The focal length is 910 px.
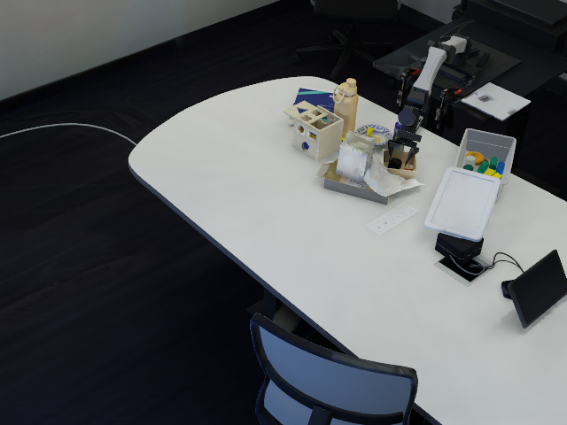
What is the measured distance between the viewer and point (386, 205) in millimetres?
3349

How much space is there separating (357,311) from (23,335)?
1577 mm

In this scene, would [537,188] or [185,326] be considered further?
[185,326]

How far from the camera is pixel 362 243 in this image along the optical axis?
3173 mm

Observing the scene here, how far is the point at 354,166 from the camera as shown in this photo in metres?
3.35

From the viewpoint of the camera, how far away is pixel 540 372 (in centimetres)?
274.1

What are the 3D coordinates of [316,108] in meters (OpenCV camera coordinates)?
(0.132, -0.414, 3.609)

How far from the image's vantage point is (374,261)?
10.167ft

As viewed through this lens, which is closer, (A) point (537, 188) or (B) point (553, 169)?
(A) point (537, 188)

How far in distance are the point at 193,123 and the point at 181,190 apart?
460 millimetres

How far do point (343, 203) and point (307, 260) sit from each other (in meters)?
0.36

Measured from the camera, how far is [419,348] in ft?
9.16

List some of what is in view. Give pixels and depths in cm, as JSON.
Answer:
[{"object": "chair", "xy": [344, 10], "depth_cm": 519.4}, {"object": "black tablet display", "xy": [548, 291], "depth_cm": 292.2}, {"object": "white container lid", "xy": [458, 194], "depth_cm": 325.8}, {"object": "cardboard box", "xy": [343, 187], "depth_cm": 337.4}, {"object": "wooden shape sorter cube", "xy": [329, 141], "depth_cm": 353.5}, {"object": "silver tissue box", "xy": [361, 145], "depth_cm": 332.8}]

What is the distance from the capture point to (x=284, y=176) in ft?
11.35

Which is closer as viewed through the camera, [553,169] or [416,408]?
[416,408]

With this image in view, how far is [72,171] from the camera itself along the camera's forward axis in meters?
4.67

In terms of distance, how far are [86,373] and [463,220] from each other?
160.5 centimetres

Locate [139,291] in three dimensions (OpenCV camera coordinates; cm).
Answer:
(-63.4, 34.9, 399.8)
